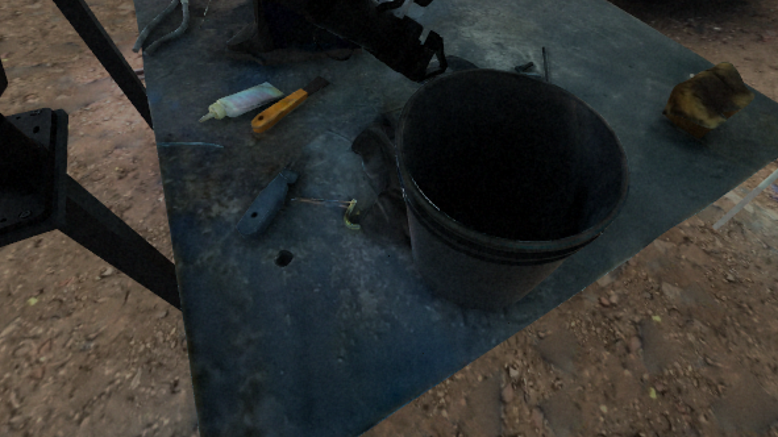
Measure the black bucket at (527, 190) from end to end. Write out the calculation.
Physical size ≈ 18.9 cm
Edge pixels: (422, 84), (563, 260)
Size in pixels = √((563 - 422)² + (260 - 84)²) = 226 px
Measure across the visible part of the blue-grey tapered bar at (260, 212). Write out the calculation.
Physical size ≈ 10.4 cm
Edge pixels: (243, 237), (292, 169)
Size in pixels = √((292 - 243)² + (237 - 169)²) = 84 px
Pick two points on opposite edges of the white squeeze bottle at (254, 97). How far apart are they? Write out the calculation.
Physical size ≈ 9.1 cm
Edge pixels: (224, 109), (278, 89)
Size in pixels = √((278 - 224)² + (109 - 89)²) = 58 px
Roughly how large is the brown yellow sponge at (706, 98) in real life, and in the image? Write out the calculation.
Physical size ≈ 13.6 cm
Edge pixels: (674, 123), (739, 74)
Size in pixels = √((739 - 674)² + (123 - 74)²) = 81 px
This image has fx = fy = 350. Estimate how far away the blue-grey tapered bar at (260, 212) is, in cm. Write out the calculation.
Depth = focal length × physical size / size in pixels = 350 × 10.4 / 84 = 43.3 cm
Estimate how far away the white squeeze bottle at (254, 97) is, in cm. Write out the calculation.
Depth = focal length × physical size / size in pixels = 350 × 9.1 / 58 = 54.9 cm
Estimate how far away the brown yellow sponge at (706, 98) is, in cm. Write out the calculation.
Depth = focal length × physical size / size in pixels = 350 × 13.6 / 81 = 58.8 cm
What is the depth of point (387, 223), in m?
0.42
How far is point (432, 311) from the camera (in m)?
0.37
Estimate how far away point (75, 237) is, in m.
0.51
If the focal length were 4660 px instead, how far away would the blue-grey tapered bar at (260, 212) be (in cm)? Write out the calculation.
Depth = focal length × physical size / size in pixels = 4660 × 10.4 / 84 = 577.0 cm
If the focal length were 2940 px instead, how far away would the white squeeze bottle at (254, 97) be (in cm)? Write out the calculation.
Depth = focal length × physical size / size in pixels = 2940 × 9.1 / 58 = 461.3 cm
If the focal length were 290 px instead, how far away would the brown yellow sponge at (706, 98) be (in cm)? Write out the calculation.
Depth = focal length × physical size / size in pixels = 290 × 13.6 / 81 = 48.7 cm
